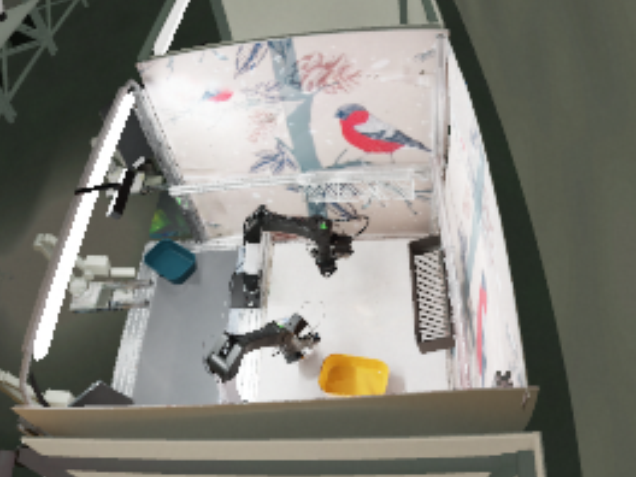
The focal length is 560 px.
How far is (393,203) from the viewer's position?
236.7 cm

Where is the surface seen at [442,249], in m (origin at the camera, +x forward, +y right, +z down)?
(1.825, 0.405, 0.027)

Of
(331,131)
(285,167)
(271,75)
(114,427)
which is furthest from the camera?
(285,167)

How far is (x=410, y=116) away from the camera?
6.634 ft

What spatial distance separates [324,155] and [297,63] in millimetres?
424

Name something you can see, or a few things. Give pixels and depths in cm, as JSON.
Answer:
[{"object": "dark grey basket", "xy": [413, 251], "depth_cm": 193.4}]

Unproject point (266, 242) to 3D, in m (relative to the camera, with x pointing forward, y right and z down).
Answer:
(2.505, -0.229, 0.015)

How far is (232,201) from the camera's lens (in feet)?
7.83

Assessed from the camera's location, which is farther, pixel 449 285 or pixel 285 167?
pixel 285 167

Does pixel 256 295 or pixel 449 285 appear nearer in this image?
pixel 449 285

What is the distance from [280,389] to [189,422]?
0.94 m

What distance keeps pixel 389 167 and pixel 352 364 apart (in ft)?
2.58

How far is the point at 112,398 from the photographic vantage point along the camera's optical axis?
4.733 feet

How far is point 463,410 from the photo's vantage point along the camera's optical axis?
0.99 m

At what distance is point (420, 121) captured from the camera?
203.3 cm

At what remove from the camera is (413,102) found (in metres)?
1.97

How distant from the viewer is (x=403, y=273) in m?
2.29

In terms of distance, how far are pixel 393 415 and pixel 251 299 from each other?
50.27 inches
